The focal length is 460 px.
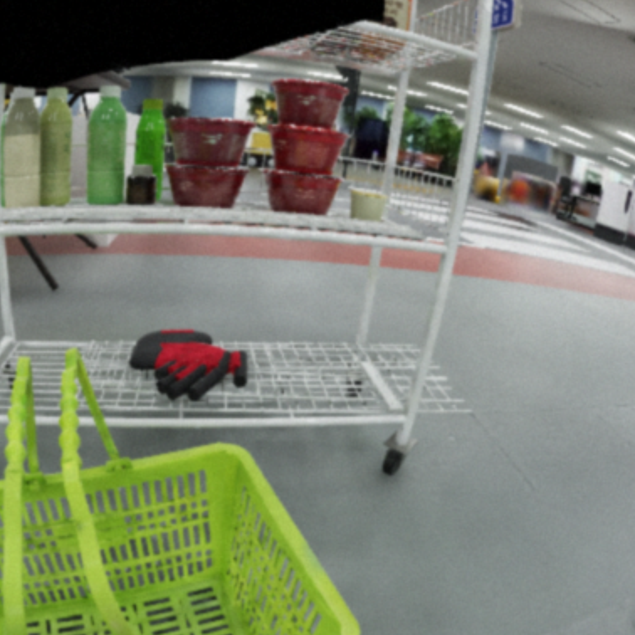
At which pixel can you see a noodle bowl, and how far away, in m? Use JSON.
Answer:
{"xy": [314, 141], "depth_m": 0.601}

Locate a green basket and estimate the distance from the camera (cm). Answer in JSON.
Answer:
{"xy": [227, 489], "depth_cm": 45.5}

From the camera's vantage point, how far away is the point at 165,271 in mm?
1599

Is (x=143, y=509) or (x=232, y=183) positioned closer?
(x=143, y=509)

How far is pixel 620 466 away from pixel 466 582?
1.785 feet

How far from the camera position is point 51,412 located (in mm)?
737

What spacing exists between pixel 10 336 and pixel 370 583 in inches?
28.86

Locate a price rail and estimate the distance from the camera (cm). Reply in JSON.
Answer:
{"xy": [133, 207], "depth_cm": 57.4}

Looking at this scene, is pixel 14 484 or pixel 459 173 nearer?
pixel 14 484

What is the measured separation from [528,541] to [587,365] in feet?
3.06

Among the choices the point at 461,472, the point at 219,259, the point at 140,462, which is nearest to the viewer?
the point at 140,462

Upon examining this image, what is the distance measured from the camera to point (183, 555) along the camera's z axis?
1.486 feet

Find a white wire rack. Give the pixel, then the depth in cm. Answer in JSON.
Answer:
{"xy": [444, 271], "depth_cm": 61.2}

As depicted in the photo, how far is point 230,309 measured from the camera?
1.32 m

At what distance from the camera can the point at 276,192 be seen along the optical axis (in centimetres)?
64.0

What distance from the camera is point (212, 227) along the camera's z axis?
1.706ft

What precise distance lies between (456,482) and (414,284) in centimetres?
121.3

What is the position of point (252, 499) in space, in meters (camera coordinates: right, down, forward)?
(-0.061, 0.172, 0.411)

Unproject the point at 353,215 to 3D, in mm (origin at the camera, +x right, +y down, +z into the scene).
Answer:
(55, -155, 696)

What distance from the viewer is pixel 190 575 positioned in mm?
466

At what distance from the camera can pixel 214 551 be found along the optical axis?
0.47 meters
